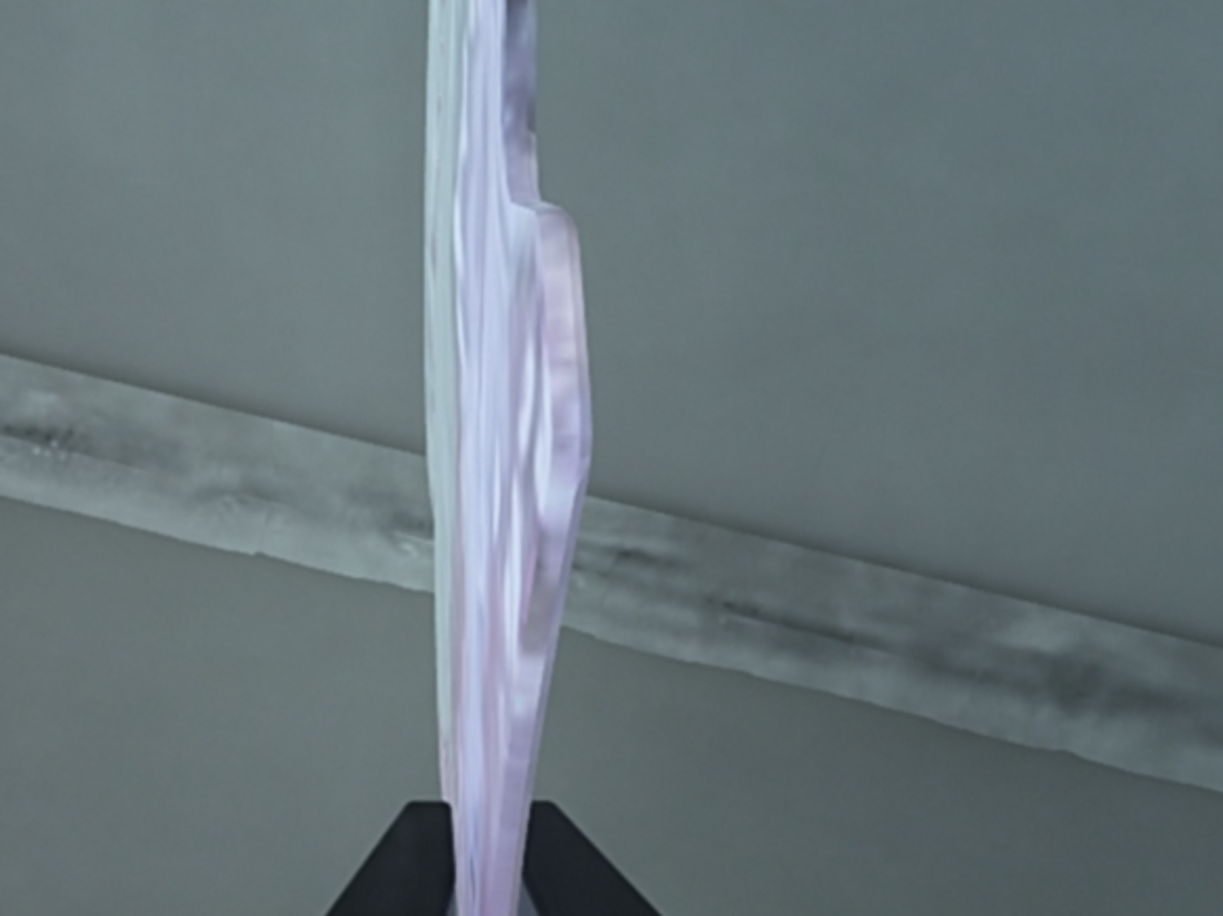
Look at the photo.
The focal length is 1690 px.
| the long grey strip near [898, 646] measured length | 2.8 inches. |
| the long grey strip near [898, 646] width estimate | 1.1 inches. |
